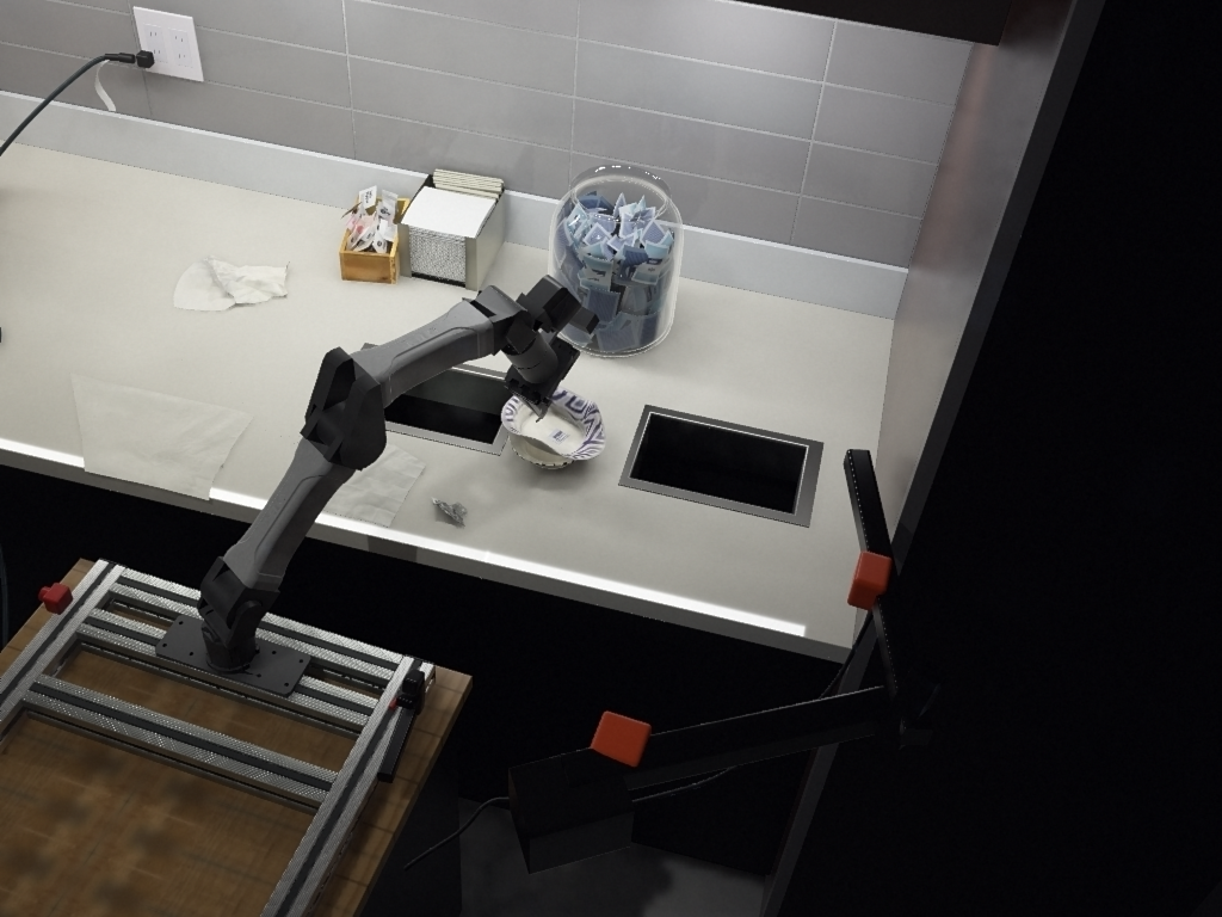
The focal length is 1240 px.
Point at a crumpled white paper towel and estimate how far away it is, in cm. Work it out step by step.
Pixel: (252, 283)
Edge pixels: (179, 281), (286, 289)
Apparent span = sqrt((286 - 179)^2 + (289 - 281)^2) = 107 px
Physical span: about 18.4 cm
Distance from the camera = focal length * physical span / apparent span = 1240 * 18.4 / 107 = 213.2 cm
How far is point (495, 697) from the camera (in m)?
2.056
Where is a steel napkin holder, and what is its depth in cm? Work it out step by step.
Pixel: (464, 247)
Edge pixels: (443, 282), (460, 173)
Apparent span = sqrt((460 - 443)^2 + (282 - 173)^2) = 110 px
Physical span: about 20.3 cm
Distance from the camera = focal length * physical span / apparent span = 1240 * 20.3 / 110 = 228.8 cm
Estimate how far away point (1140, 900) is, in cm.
187.2
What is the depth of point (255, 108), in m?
2.228
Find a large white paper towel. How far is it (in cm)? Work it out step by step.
Pixel: (176, 460)
Edge pixels: (78, 423), (227, 456)
Apparent span = sqrt((227 - 78)^2 + (456 - 423)^2) = 153 px
Physical span: about 23.7 cm
Distance from the camera = focal length * physical span / apparent span = 1240 * 23.7 / 153 = 192.1 cm
